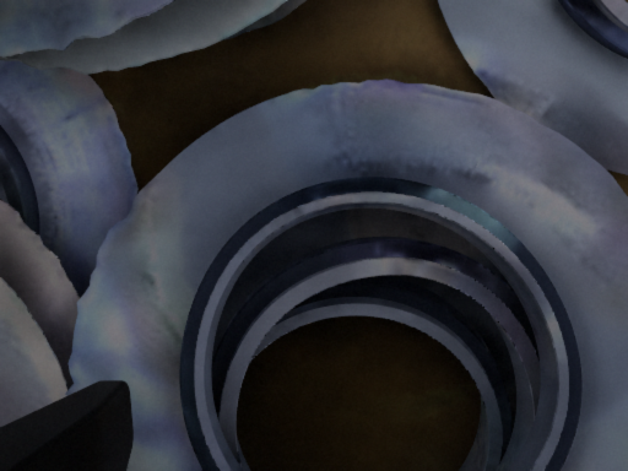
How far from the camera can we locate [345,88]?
137 mm

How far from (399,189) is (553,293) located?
1.26 inches

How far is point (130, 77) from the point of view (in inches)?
5.88

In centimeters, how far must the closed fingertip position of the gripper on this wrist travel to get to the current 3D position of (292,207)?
3.9

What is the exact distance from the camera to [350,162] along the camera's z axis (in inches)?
5.34

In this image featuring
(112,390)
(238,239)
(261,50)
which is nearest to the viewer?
(112,390)

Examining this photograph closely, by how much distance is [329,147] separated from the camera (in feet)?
0.446

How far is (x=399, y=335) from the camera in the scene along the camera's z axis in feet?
0.530

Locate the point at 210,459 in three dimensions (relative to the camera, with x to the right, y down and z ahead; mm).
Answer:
(-17, 37, 120)

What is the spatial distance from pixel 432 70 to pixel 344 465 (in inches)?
3.63

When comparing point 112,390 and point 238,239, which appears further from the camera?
point 238,239

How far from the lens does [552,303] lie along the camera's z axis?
12.3cm

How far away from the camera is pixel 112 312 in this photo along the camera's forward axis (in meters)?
0.133

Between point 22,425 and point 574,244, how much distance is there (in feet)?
0.321

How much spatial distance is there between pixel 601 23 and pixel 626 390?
68 millimetres

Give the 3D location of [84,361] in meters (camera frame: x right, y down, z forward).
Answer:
(-0.042, 0.023, 0.132)

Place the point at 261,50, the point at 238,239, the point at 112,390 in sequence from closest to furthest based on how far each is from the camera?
the point at 112,390, the point at 238,239, the point at 261,50

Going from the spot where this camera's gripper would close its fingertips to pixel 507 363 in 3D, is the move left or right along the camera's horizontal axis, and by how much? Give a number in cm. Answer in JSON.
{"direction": "right", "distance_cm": 3.2}

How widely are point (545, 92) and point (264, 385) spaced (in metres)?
0.088

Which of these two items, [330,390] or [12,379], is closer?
[12,379]

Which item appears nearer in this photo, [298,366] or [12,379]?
[12,379]

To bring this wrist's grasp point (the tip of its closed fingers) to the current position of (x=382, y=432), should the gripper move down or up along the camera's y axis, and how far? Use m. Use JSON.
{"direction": "down", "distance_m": 0.019}

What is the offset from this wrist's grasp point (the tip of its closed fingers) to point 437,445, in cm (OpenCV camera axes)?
(1.8, 2.3, 6.1)

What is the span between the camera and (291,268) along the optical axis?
0.134 meters

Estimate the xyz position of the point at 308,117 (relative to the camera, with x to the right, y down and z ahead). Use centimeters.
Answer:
(-0.1, -2.2, 13.7)

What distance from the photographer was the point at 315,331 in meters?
0.162
